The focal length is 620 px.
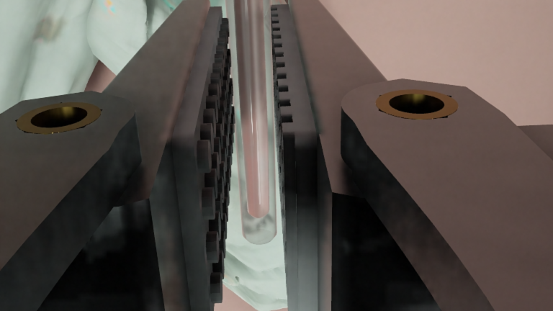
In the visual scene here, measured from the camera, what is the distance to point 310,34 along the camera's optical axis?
3.21 inches

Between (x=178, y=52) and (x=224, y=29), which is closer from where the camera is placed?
(x=178, y=52)

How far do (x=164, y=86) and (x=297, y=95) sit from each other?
0.046 feet

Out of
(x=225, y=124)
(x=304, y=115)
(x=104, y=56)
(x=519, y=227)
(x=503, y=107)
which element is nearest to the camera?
(x=519, y=227)

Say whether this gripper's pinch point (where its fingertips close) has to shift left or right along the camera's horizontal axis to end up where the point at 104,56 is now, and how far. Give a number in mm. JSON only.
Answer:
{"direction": "left", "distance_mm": 47}

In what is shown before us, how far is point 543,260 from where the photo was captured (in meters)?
0.028

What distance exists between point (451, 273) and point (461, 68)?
192 millimetres

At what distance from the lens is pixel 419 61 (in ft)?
0.691

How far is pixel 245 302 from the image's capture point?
0.842 ft

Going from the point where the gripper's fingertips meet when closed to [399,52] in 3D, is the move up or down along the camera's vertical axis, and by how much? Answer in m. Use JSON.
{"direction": "up", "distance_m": 0.020}

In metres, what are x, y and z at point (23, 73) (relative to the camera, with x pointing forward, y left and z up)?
(0.176, 0.072, 0.023)

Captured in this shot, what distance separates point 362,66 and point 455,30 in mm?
148

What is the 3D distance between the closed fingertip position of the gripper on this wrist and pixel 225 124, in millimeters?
20

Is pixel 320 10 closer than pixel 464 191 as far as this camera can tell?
No

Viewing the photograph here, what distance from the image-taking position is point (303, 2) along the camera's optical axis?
0.099 m

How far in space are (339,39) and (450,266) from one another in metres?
0.053

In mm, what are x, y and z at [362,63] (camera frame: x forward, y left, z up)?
(70, -10, 10)

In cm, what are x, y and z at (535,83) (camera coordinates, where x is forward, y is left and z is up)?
(21.0, -8.7, 2.4)

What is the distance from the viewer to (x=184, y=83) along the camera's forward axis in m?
0.067

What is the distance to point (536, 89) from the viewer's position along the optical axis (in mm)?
211

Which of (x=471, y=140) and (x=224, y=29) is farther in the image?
(x=224, y=29)

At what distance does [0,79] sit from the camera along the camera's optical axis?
17.0cm

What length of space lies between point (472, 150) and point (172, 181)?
0.027 metres

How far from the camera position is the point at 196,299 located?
0.063 metres

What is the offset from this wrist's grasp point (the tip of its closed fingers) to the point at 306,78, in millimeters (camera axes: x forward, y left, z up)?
(-39, -7, -6)

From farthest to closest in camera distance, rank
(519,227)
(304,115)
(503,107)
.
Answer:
1. (503,107)
2. (304,115)
3. (519,227)

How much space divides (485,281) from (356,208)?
0.017m
